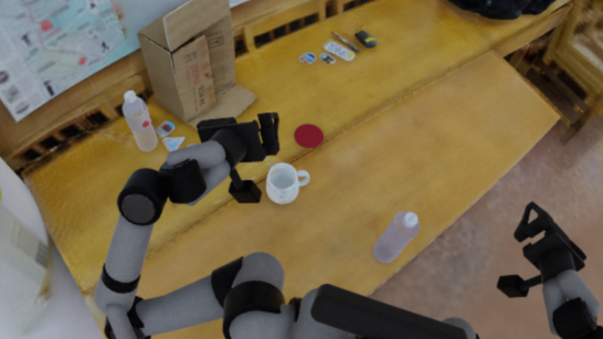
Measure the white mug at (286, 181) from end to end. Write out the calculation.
Actual size ≈ 10.8 cm
Edges: (278, 202), (292, 166)
Apparent size = √((292 − 278)² + (202 − 166)²) = 39 px
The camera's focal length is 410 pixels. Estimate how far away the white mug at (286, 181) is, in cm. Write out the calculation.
Distance = focal length × actual size ÷ apparent size = 410 × 10.8 ÷ 39 = 113.5 cm
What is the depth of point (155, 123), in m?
1.198
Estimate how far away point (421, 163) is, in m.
1.267
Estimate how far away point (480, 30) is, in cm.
154.1
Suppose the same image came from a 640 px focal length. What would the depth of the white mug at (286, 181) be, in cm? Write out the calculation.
Distance = focal length × actual size ÷ apparent size = 640 × 10.8 ÷ 39 = 177.2 cm
